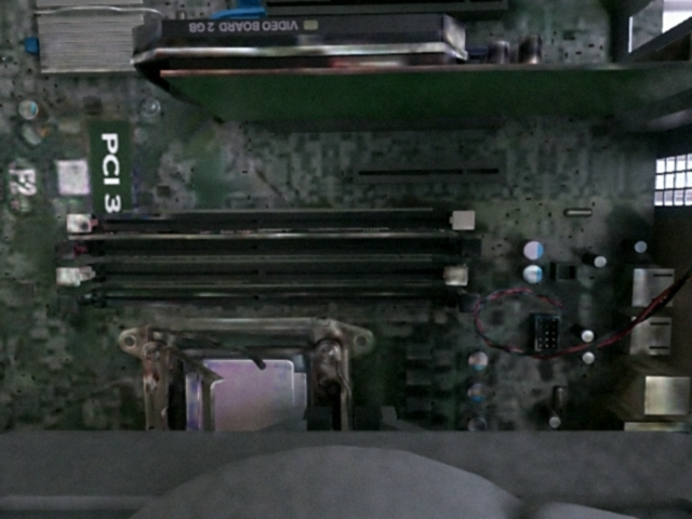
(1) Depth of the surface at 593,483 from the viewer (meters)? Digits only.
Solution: 0.11
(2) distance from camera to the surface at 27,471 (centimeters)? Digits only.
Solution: 11
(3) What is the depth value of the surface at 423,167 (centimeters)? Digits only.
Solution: 19
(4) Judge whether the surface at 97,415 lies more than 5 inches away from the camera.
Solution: Yes.
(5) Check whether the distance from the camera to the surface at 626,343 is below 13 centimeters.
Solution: No.
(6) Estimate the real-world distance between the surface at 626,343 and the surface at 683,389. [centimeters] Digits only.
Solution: 2
